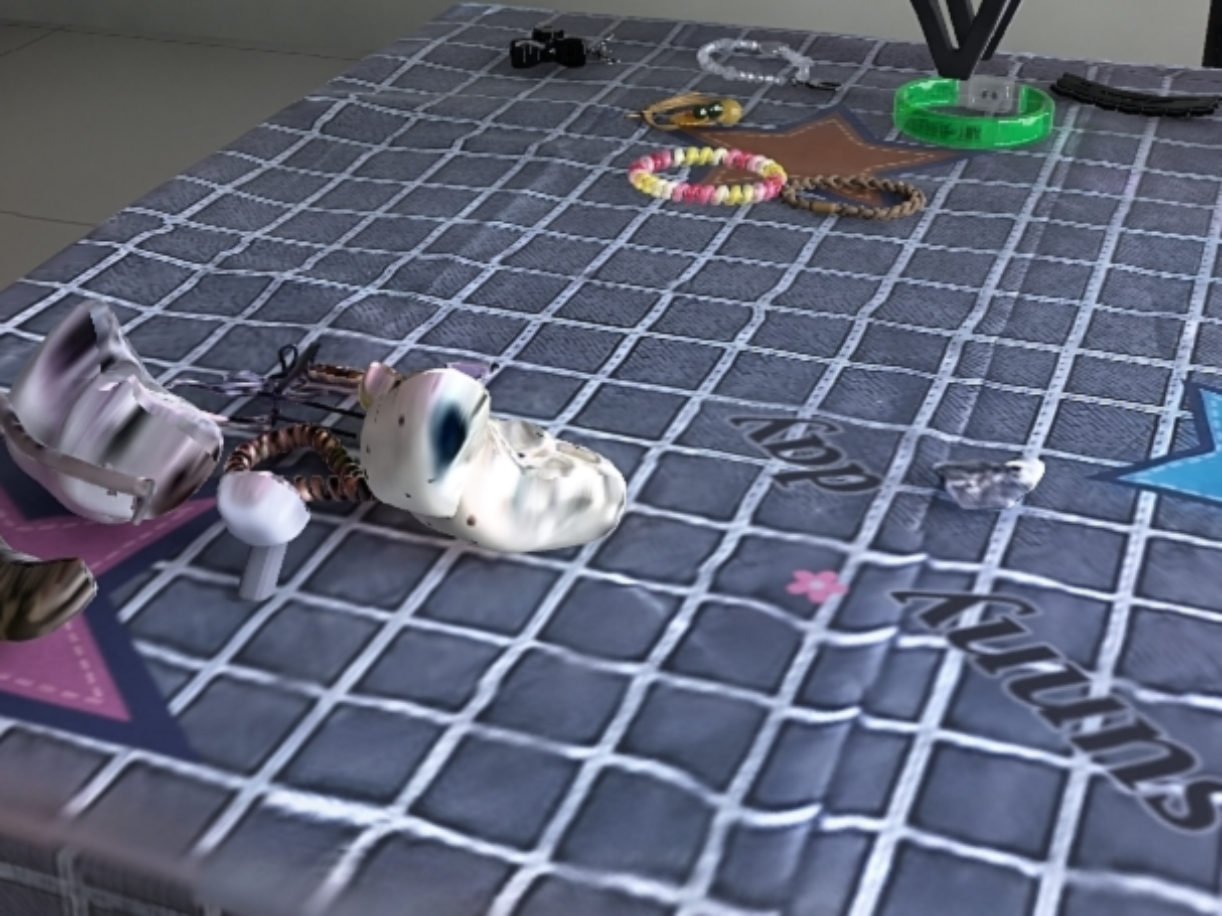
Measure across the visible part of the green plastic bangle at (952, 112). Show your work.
Actual size ≈ 7.6 cm
Opposite edges: (894, 112), (1052, 112)
Size in pixels = 1052 − 894 = 158 px
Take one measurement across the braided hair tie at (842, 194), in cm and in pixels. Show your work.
Actual size ≈ 6.6 cm
Opposite edges: (781, 187), (923, 205)
Size in pixels = √((923 − 781)² + (205 − 187)²) = 143 px
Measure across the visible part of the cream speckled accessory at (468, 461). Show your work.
Actual size ≈ 8.7 cm
Opposite edges: (368, 409), (607, 535)
Size in pixels = √((607 − 368)² + (535 − 409)²) = 270 px
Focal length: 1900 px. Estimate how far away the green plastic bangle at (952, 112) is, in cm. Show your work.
Depth = focal length × actual size ÷ size in pixels = 1900 × 7.6 ÷ 158 = 91.4 cm
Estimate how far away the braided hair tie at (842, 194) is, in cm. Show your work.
Depth = focal length × actual size ÷ size in pixels = 1900 × 6.6 ÷ 143 = 87.7 cm
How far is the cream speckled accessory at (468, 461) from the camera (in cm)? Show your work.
Depth = focal length × actual size ÷ size in pixels = 1900 × 8.7 ÷ 270 = 61.2 cm
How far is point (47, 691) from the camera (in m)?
0.543
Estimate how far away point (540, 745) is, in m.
0.513
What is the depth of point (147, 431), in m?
0.601
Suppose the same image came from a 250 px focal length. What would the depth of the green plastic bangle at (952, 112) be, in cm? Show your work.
Depth = focal length × actual size ÷ size in pixels = 250 × 7.6 ÷ 158 = 12.0 cm
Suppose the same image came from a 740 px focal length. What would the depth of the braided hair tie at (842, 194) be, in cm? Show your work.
Depth = focal length × actual size ÷ size in pixels = 740 × 6.6 ÷ 143 = 34.2 cm
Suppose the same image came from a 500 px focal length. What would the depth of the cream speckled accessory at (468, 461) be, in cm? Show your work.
Depth = focal length × actual size ÷ size in pixels = 500 × 8.7 ÷ 270 = 16.1 cm
